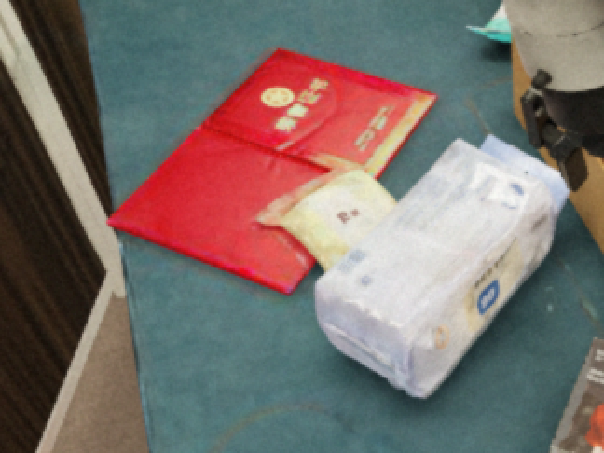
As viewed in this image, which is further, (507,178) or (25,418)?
(25,418)

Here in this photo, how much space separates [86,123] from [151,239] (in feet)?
2.660

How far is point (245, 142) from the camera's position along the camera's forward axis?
41.02 inches

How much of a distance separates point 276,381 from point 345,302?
0.127m

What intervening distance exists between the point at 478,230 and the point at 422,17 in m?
0.462

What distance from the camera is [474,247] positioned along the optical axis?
0.764 meters

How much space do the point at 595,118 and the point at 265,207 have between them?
0.426 meters

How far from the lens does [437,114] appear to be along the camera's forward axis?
1.036 meters

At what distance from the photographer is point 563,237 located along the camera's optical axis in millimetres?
889

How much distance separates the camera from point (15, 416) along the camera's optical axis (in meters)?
1.540

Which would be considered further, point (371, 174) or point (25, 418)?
point (25, 418)

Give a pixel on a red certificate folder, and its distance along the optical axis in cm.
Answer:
(299, 138), 103.1 cm

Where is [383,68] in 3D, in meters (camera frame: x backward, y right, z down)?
(-1.104, 0.097, -0.187)

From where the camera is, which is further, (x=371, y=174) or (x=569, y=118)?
(x=371, y=174)

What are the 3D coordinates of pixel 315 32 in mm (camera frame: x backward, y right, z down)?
(-1166, 21, -237)

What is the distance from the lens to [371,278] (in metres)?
0.755

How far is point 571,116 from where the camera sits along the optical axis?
0.606 metres

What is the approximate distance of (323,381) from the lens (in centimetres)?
82.1
